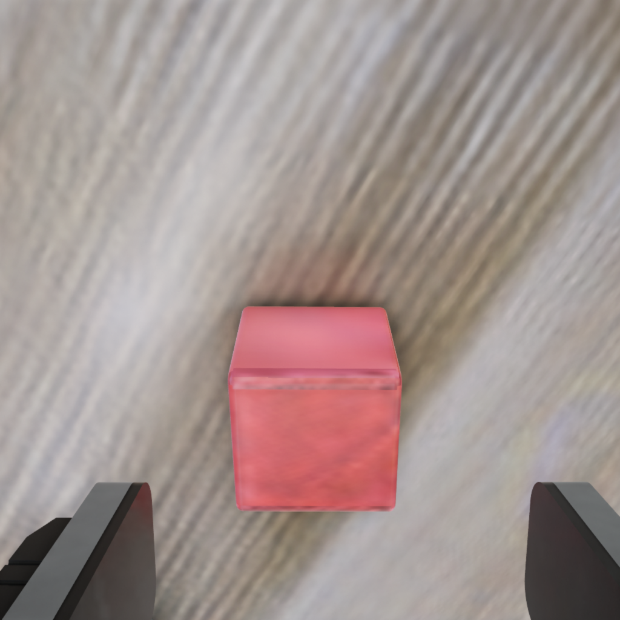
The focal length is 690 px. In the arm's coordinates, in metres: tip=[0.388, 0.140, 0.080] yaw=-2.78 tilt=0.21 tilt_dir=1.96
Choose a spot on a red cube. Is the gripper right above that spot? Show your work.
Red cube: pixel (301, 402)
Where the gripper would land: (335, 455)
Error right in the picture ≈ -0.007 m
Error up in the picture ≈ 0.011 m
Picture right, in the arm's axes = (cos(yaw), sin(yaw)) = (cos(-2.78), sin(-2.78)) = (-0.935, -0.354)
Picture up, in the arm's axes = (-sin(yaw), cos(yaw)) = (0.354, -0.935)
Move = error right × picture right + error up × picture up = -0.007 × (-0.935, -0.354) + 0.011 × (0.354, -0.935) = (0.010, -0.008) m
Goal = tip + move = (0.388, 0.140) + (0.010, -0.008) = (0.398, 0.132) m
Distance to move = √(0.010² + (-0.008)²) = 0.013 m
Lined up (within 0.02 m)? 0.013 < 0.02, so yes
